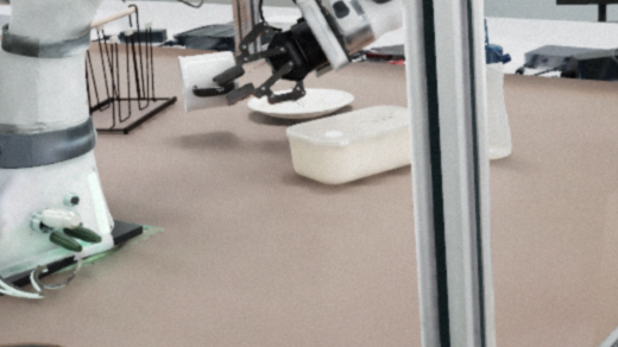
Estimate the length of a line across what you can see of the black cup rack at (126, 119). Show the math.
Real size ≈ 19.5 cm
Opposite edges: (103, 16), (139, 124)
Apparent size = √((139 - 103)² + (124 - 16)²) = 114 px
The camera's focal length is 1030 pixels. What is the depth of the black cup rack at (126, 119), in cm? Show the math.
Distance = focal length · real size / apparent size = 1030 · 19.5 / 114 = 176.2 cm
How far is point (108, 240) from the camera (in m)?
1.179
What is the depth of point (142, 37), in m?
2.668
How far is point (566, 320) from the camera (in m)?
0.964
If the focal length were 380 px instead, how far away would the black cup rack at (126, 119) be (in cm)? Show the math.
Distance = focal length · real size / apparent size = 380 · 19.5 / 114 = 65.0 cm
